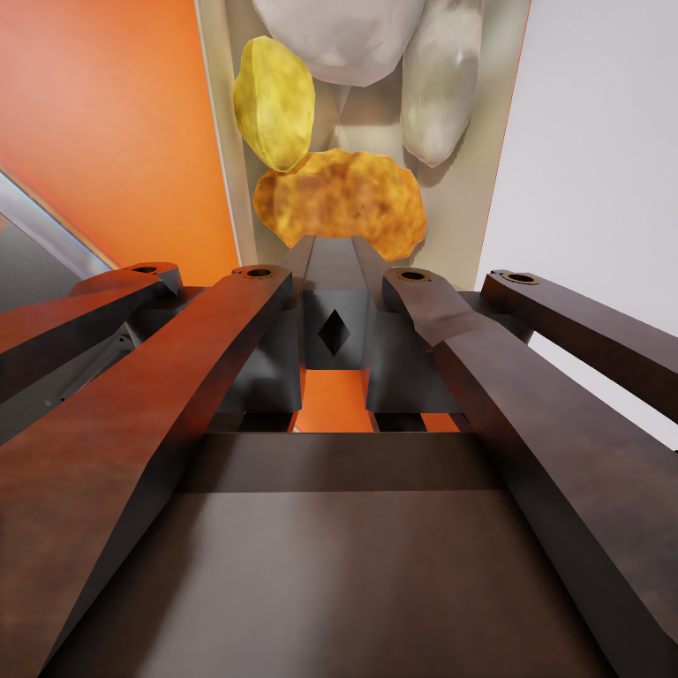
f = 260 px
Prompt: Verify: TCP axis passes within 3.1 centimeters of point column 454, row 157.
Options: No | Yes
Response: No

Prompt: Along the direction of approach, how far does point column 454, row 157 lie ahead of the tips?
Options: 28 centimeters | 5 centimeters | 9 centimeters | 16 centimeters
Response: 5 centimeters

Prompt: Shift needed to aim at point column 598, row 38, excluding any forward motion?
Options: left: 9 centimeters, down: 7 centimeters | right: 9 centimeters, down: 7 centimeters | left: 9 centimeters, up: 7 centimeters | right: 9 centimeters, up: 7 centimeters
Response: right: 9 centimeters, up: 7 centimeters

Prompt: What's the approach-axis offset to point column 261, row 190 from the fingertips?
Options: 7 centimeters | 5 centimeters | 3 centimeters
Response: 3 centimeters

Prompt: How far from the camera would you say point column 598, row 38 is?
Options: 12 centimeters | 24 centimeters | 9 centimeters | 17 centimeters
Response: 9 centimeters

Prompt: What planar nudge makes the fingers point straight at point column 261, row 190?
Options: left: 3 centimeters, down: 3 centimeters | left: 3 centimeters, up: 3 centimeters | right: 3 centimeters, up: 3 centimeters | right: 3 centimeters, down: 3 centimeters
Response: left: 3 centimeters, up: 3 centimeters

